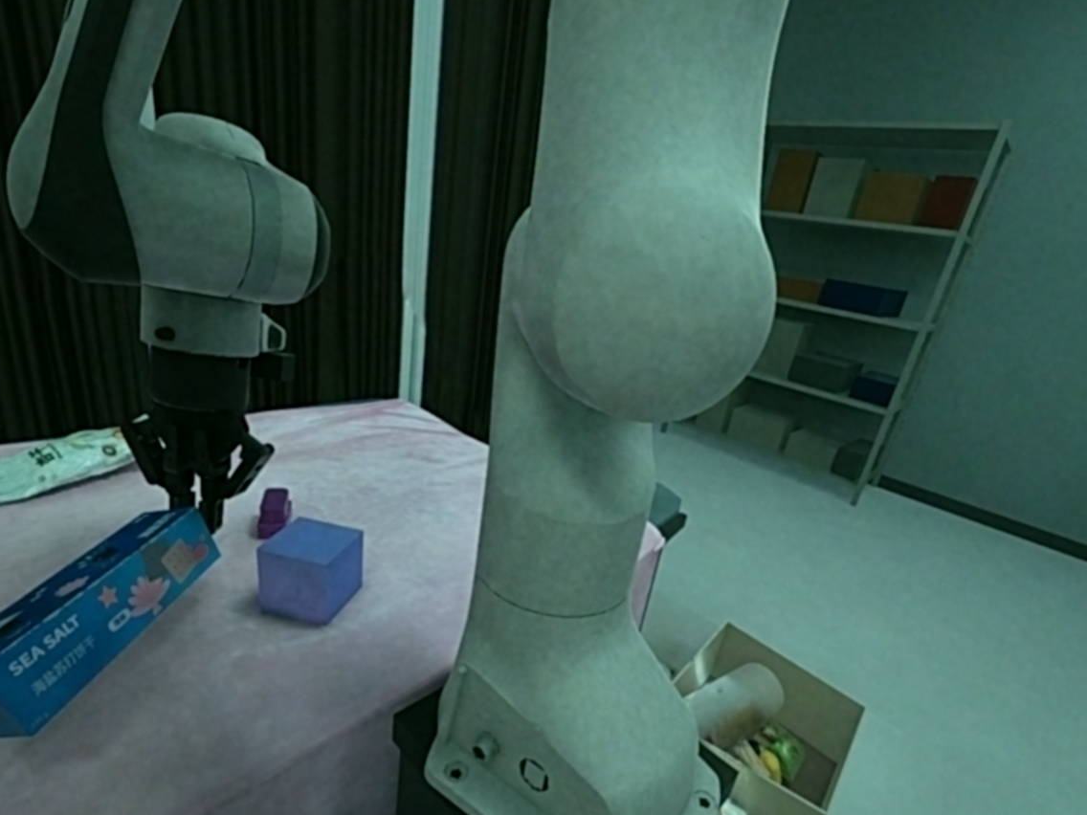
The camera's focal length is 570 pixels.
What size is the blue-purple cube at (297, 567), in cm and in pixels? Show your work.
Physical size ≈ 10.8 cm
Opposite edges: (256, 558), (362, 582)
Size in the image = √((362 - 256)² + (582 - 558)²) = 109 px
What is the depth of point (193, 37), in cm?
95.3
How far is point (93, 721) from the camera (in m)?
0.412
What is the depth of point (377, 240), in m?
1.204
